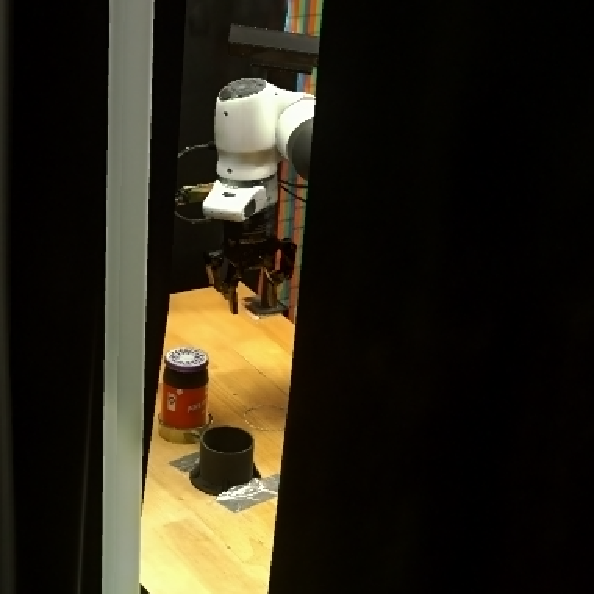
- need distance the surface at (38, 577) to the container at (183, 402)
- Somewhere around 0.74 m.
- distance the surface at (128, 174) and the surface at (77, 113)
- 0.35 m
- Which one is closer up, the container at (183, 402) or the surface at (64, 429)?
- Closer: the surface at (64, 429)
